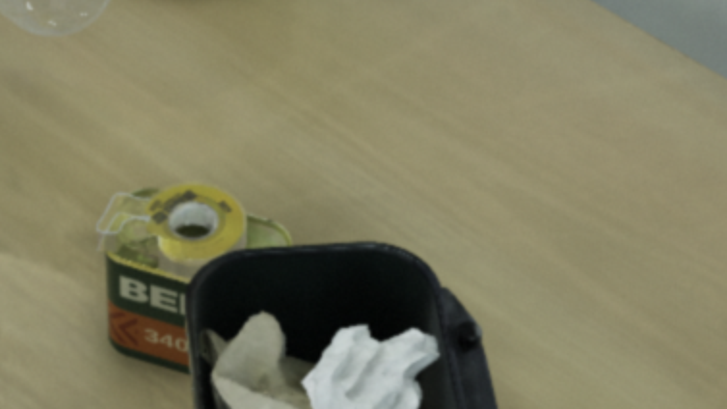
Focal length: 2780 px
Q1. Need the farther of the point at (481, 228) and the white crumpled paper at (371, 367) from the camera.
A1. It's the point at (481, 228).

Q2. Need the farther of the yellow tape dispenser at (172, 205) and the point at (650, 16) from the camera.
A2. It's the point at (650, 16).

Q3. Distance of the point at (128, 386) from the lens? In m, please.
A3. 1.5 meters from the camera.

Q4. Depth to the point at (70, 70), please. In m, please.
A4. Depth: 1.7 meters.

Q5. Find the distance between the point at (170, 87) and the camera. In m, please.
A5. 1.7 meters from the camera.

